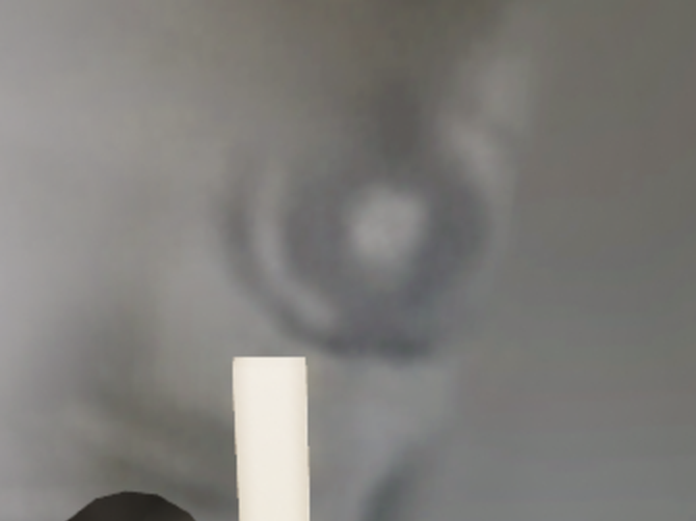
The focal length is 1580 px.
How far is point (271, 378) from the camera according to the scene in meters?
0.119

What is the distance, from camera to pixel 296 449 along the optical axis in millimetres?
121

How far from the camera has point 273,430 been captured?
0.395 ft

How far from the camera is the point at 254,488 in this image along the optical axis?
0.122 meters

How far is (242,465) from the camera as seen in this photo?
0.122 metres

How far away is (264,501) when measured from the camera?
4.83 inches
